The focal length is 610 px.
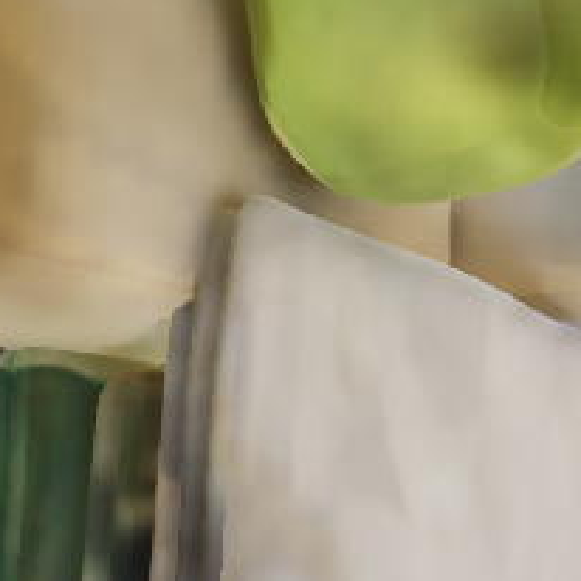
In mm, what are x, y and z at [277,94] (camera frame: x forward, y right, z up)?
(123, -2, 33)

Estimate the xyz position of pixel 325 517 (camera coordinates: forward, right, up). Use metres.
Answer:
(0.111, 0.007, -0.044)

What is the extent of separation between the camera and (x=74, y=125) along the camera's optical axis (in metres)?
0.10

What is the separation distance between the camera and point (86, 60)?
0.11m

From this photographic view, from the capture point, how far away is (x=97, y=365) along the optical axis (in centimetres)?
16.6

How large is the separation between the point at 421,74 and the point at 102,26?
0.172 feet

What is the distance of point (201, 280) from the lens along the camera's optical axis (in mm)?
118

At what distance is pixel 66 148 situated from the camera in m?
0.10

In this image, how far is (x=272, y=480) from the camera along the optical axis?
0.10m

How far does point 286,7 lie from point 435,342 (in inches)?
2.80

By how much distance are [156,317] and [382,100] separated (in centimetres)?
5.8

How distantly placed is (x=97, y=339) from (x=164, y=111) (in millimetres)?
56

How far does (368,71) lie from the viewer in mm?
107

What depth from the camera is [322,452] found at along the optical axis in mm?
113
